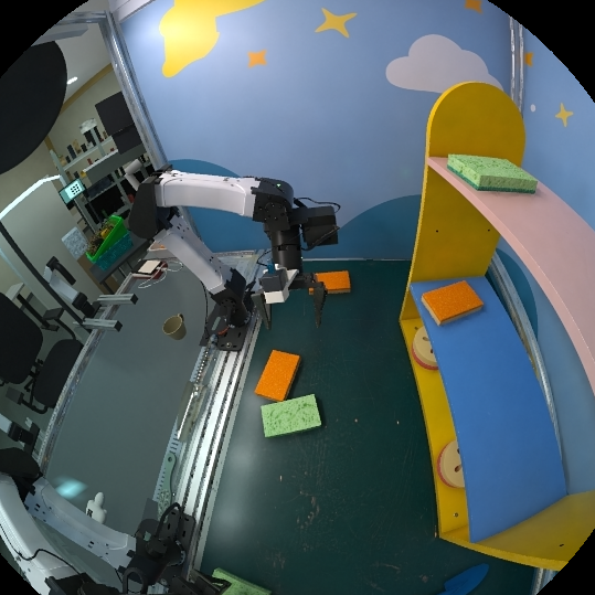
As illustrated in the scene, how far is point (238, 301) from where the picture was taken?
586 mm

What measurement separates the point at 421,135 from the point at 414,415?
66.5cm

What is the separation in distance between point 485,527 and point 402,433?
0.259 m

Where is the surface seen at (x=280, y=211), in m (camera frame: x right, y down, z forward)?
(-0.026, -0.141, 0.404)

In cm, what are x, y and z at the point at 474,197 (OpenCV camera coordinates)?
(19.4, -11.4, 22.3)

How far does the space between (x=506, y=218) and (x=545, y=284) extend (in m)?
0.086

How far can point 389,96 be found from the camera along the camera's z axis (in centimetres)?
46.4

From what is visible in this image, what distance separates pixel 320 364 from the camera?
1.861ft

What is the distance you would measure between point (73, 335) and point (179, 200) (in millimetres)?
1616

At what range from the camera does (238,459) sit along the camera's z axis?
1.447ft

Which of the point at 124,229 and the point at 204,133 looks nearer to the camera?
the point at 204,133

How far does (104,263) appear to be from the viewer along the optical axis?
1.367m

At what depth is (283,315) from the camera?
684 mm

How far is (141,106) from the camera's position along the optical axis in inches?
20.55

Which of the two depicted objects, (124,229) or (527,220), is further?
(124,229)

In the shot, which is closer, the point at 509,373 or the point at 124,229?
the point at 509,373

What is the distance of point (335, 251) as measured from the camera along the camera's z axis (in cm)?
86.3
